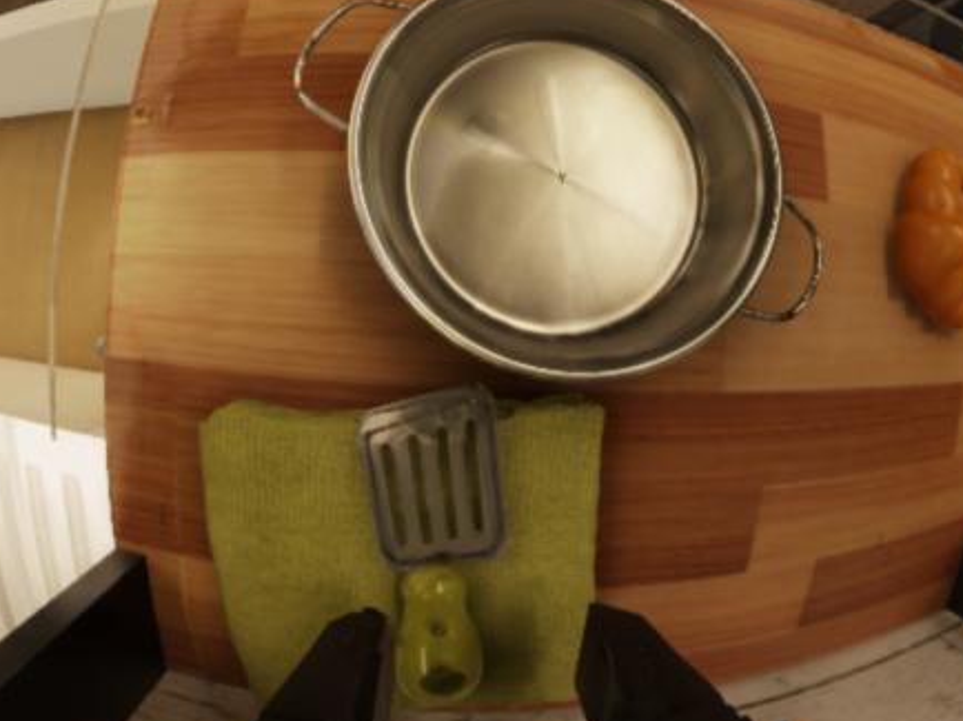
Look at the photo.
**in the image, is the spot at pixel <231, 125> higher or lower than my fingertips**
The spot at pixel <231, 125> is higher in the image.

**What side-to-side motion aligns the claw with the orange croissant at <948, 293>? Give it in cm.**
Roughly 15.5 cm to the right.

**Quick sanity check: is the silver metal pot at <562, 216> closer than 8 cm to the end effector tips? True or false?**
false

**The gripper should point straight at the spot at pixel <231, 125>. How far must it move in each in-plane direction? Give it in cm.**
Just 6.9 cm to the left and 12.5 cm up.

